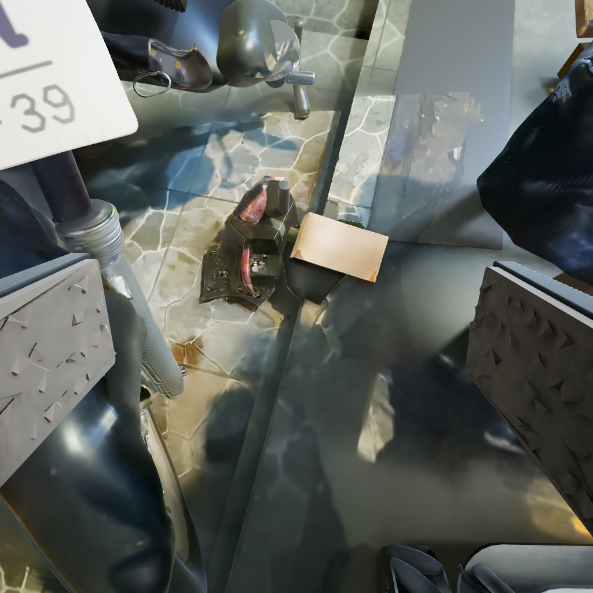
### Would the gripper have to move left or right to meet the point at (142, 524)?
(A) left (B) right
(A)

### Distance-wise, which is closer to the fingertips: the point at (119, 445) or the point at (114, 585)?
(A) the point at (114, 585) (B) the point at (119, 445)
(B)

### how far in front of the tool tip is the point at (142, 524), along the approach
(A) 37.9 cm (B) 23.3 cm (C) 14.4 cm (D) 8.8 cm
(C)

